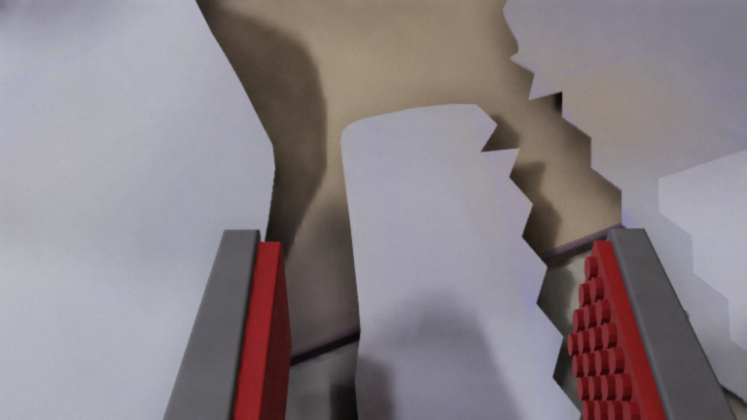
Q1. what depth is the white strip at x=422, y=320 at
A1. About 14.1 centimetres

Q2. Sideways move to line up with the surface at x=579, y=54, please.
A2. Right: 3.5 centimetres

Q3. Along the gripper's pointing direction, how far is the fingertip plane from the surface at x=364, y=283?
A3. About 2.0 centimetres

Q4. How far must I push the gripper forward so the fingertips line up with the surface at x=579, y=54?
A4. About 7.6 centimetres

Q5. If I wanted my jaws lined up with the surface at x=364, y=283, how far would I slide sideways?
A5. Left: 1.0 centimetres

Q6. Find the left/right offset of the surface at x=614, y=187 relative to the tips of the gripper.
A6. Right: 3.8 centimetres

